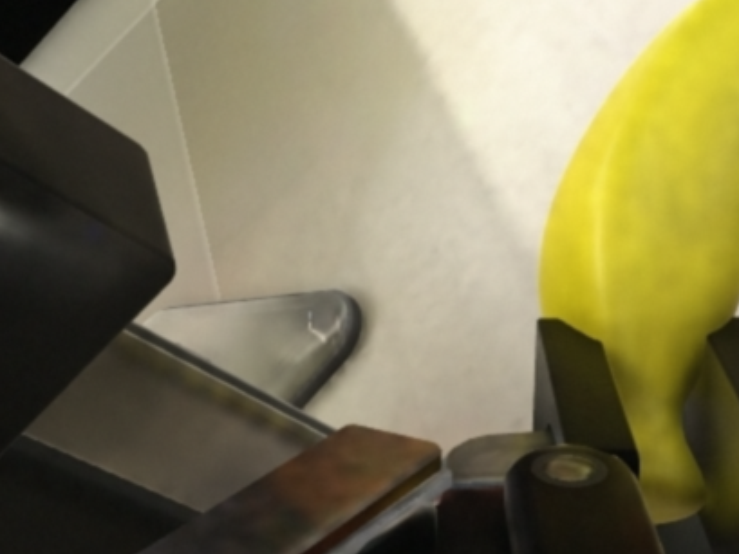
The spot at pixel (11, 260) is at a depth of 13.5 centimetres.
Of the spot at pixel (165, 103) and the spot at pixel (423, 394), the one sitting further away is the spot at pixel (165, 103).
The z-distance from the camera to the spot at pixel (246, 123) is 137.1 centimetres.
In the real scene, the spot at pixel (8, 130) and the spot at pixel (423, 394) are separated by 90.2 centimetres, point to point.
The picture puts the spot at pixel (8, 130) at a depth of 13.5 centimetres.
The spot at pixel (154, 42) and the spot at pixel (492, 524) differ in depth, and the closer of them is the spot at pixel (492, 524).
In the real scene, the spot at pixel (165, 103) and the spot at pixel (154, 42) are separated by 11.8 centimetres, point to point.
